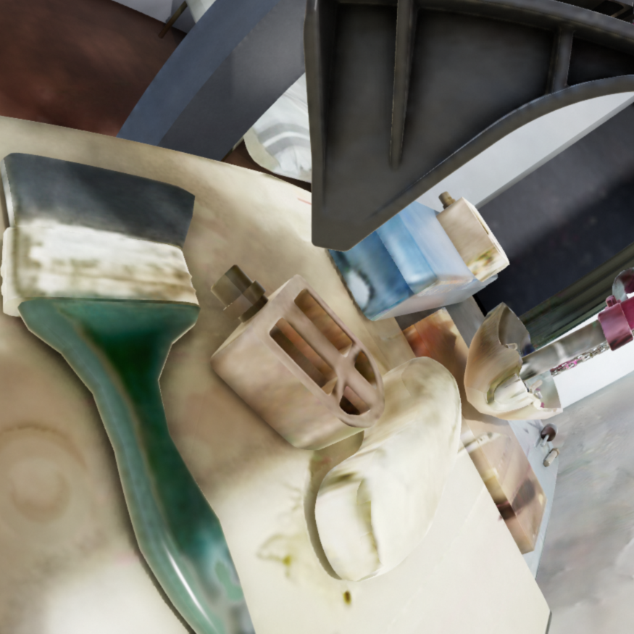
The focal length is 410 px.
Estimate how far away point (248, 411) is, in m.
0.18
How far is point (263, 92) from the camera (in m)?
0.59
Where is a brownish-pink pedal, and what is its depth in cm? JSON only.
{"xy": [268, 348], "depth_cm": 16.1}
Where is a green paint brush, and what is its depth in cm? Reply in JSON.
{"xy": [129, 288], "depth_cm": 14.2}
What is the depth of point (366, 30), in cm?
9.3
